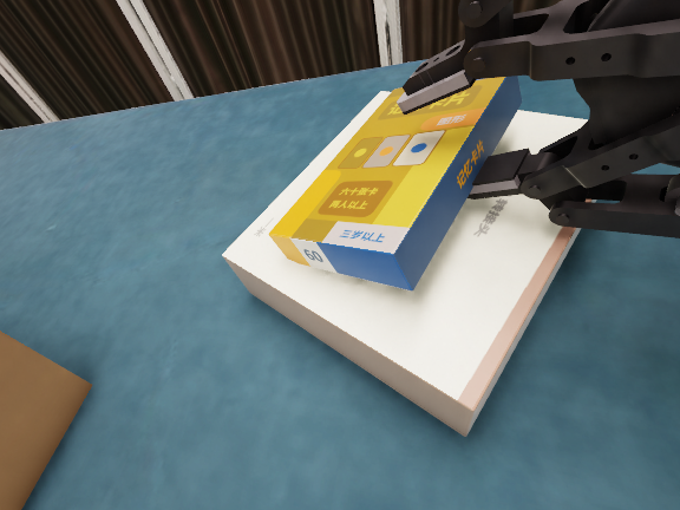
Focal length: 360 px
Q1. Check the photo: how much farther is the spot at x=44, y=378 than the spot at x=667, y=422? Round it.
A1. 3 centimetres

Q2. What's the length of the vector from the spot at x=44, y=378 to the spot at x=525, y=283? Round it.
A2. 29 centimetres

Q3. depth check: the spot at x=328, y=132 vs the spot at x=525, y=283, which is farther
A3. The spot at x=328, y=132

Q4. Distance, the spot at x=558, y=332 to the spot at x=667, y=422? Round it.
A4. 5 centimetres

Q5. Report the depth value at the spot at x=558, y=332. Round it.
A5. 21 centimetres

